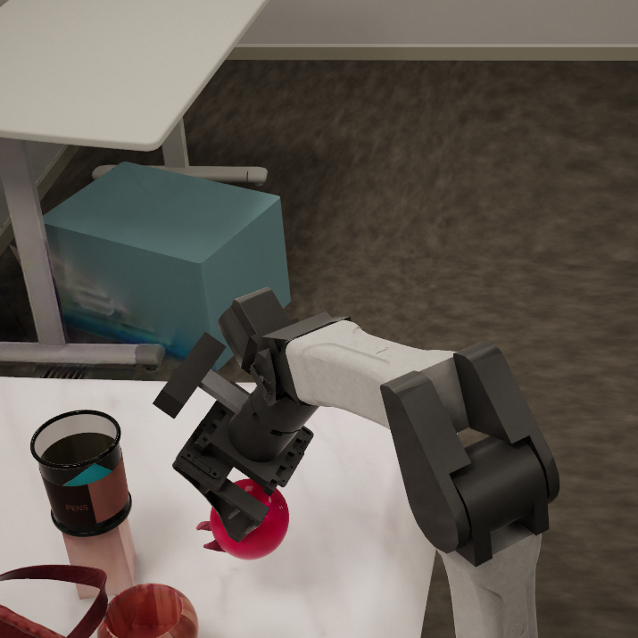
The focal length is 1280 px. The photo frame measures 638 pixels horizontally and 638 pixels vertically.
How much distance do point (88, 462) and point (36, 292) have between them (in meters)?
1.727

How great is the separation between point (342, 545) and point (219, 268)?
1492 millimetres

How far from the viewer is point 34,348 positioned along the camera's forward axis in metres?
2.979

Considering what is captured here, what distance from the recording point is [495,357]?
907 millimetres

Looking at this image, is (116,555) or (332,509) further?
(332,509)

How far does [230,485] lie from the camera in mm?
1208

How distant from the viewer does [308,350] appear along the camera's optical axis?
103.6cm

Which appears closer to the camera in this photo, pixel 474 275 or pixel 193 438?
pixel 193 438

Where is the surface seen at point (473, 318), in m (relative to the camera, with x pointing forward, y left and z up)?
(3.035, -0.367, 0.002)

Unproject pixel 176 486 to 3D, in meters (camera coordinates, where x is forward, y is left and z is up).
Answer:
(1.514, 0.169, -0.199)

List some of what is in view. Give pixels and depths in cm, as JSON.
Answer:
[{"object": "black pen container", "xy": [82, 439], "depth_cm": 133.8}]

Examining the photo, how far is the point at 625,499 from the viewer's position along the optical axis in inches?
97.65

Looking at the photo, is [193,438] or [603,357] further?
[603,357]

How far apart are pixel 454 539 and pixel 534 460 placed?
8.0 centimetres

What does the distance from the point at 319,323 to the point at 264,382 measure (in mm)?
69

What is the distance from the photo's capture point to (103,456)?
125.6 centimetres

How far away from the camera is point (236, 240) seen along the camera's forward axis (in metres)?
2.870

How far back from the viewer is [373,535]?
4.660ft
